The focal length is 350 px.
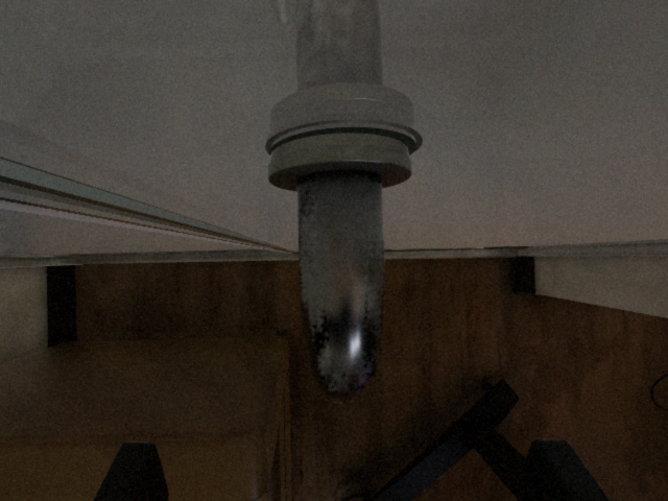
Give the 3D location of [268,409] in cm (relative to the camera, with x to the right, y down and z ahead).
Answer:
(-11.4, 27.5, 60.2)

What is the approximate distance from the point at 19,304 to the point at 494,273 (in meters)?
1.507

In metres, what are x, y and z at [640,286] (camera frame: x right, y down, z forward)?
(0.660, 0.077, 0.802)

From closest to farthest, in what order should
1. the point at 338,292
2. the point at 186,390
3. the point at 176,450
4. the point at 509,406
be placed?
the point at 338,292, the point at 176,450, the point at 186,390, the point at 509,406

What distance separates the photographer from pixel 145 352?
0.926m

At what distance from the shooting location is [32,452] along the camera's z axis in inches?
19.08

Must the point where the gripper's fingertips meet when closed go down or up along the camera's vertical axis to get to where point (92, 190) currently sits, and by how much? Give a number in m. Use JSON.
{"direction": "up", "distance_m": 0.067}

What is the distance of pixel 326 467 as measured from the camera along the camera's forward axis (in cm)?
123.4

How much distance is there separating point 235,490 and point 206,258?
0.792 m

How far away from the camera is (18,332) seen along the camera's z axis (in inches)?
37.32

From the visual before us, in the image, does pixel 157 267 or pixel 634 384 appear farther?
pixel 634 384

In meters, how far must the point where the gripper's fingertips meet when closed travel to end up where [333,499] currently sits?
1.404

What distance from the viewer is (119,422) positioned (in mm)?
537

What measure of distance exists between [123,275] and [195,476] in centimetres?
91.4

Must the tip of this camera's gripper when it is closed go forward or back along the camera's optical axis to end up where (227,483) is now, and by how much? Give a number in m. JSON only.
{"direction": "forward", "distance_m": 0.408}

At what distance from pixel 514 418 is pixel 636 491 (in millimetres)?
500

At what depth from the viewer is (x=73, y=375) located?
2.432ft

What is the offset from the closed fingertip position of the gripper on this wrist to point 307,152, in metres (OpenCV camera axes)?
(-0.006, -0.065, -0.034)

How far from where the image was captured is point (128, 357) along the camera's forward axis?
87.7 cm

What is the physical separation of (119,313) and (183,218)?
1235 mm

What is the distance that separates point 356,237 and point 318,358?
0.027 m

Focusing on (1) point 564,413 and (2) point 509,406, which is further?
(1) point 564,413

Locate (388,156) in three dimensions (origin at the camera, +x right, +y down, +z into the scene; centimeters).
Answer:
(1.0, -1.7, 6.5)

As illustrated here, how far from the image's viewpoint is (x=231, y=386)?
685 millimetres

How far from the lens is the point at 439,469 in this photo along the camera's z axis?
111.2cm

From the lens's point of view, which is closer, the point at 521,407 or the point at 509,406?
the point at 509,406

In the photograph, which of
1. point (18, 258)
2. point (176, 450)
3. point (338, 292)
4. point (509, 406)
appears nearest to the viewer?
point (338, 292)
